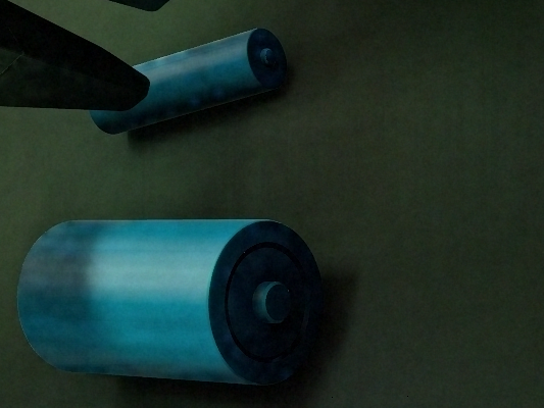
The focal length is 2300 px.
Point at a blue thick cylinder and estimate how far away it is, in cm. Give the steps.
Location: (127, 321)
Endpoints: (17, 302), (323, 302)
Apparent size = 323 - 17 = 306 px
True size ≈ 6.6 cm
Depth = focal length * true size / apparent size = 2300 * 6.6 / 306 = 49.6 cm
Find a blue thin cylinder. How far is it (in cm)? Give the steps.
Location: (182, 90)
Endpoints: (177, 52), (195, 112)
Apparent size = sqrt((195 - 177)^2 + (112 - 52)^2) = 63 px
True size ≈ 1.4 cm
Depth = focal length * true size / apparent size = 2300 * 1.4 / 63 = 51.1 cm
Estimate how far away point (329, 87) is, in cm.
50.5
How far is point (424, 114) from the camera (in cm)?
47.9
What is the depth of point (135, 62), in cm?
56.0
